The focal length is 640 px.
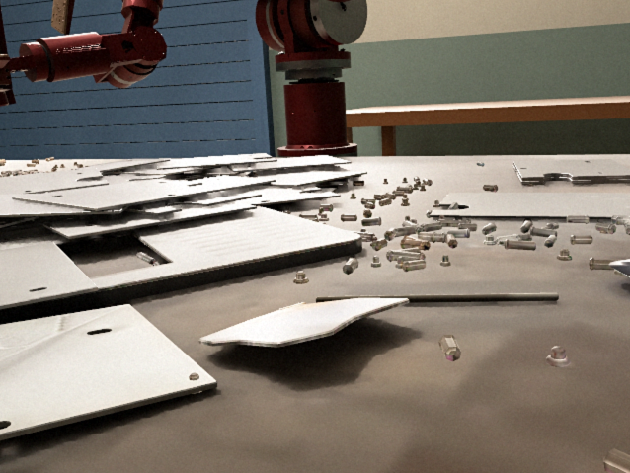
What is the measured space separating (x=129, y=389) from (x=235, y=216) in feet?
0.506

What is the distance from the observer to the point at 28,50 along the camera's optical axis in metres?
0.967

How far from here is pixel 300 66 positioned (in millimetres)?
993

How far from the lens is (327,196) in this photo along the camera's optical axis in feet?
1.016

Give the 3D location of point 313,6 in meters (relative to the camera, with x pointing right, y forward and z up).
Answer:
(-0.002, 0.950, 0.342)

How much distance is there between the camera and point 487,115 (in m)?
1.690

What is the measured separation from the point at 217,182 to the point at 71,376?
0.247 meters

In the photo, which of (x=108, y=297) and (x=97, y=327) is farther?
(x=108, y=297)

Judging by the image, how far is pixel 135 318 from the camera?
157 mm

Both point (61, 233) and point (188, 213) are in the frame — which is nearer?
point (61, 233)

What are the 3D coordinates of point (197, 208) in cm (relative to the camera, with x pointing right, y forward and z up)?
(-4.9, 26.7, 1.2)

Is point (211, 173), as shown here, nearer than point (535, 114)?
Yes

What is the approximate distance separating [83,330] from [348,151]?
90.5cm

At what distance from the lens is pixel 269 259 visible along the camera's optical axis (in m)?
0.198

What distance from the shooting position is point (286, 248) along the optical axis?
0.206 m

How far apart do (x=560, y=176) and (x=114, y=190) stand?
23.3cm

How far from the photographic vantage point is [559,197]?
29.2 centimetres
